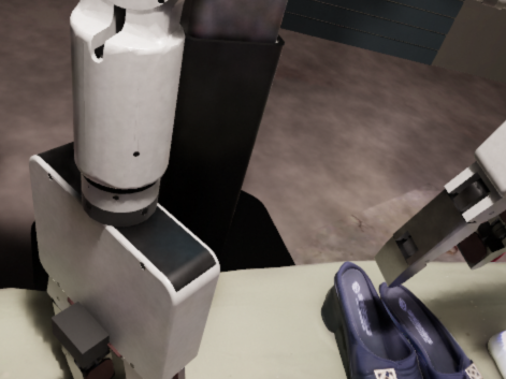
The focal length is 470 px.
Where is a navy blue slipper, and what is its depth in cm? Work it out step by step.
Location: (385, 353)
Opposite edges: (344, 369), (410, 343)
Size in the image = sqrt((410 - 344)^2 + (369 - 343)^2) = 71 px
Physical size ≈ 8.7 cm
Depth = focal length * physical size / size in the image = 470 * 8.7 / 71 = 57.6 cm
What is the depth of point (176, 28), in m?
0.228
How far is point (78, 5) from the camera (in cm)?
22.4
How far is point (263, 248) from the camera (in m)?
1.059
